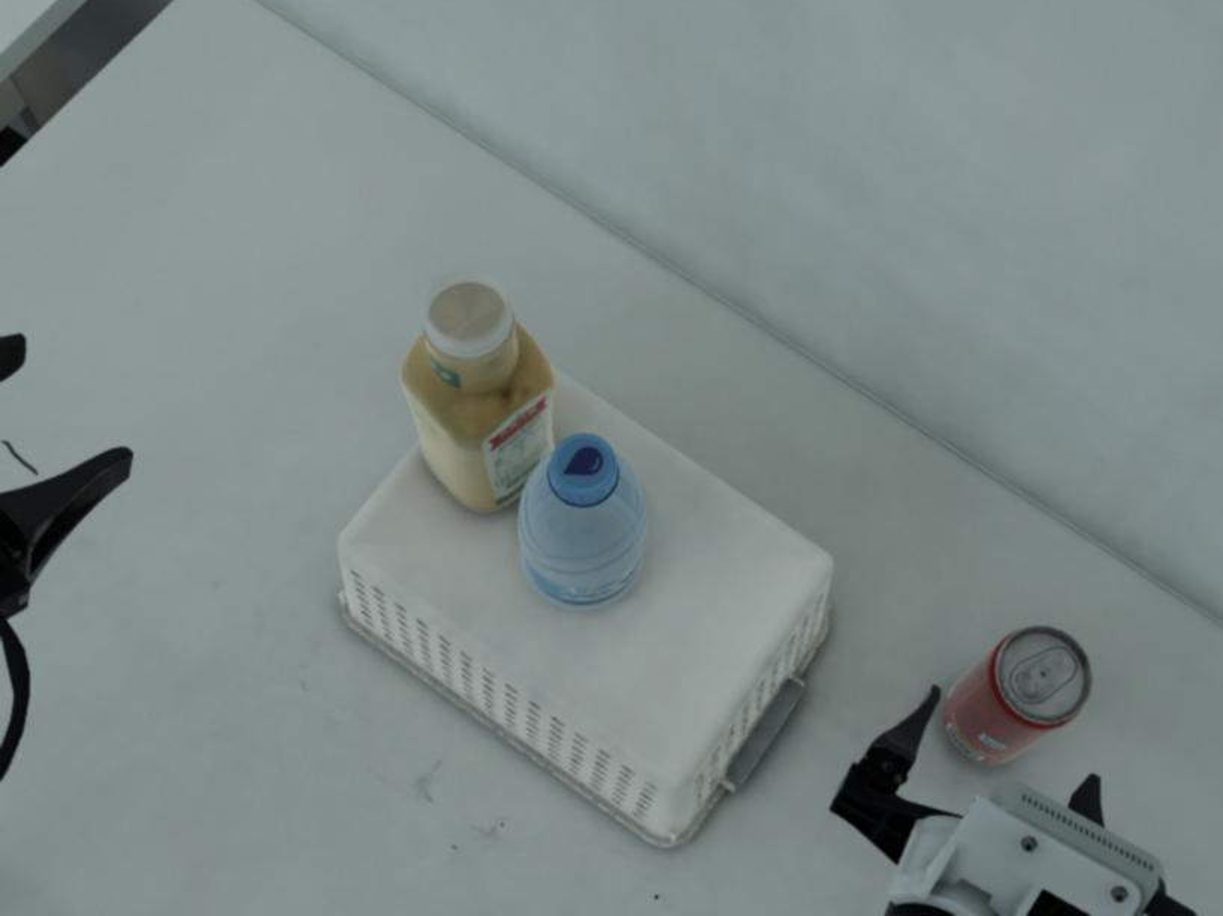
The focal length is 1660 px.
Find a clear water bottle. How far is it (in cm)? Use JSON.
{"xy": [562, 570], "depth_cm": 81.3}
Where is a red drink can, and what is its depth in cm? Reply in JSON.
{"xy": [986, 728], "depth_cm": 94.2}
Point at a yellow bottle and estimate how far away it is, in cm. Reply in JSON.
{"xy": [459, 419], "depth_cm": 78.6}
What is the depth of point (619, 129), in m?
1.010
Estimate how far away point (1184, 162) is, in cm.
71.8
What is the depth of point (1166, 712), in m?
1.049
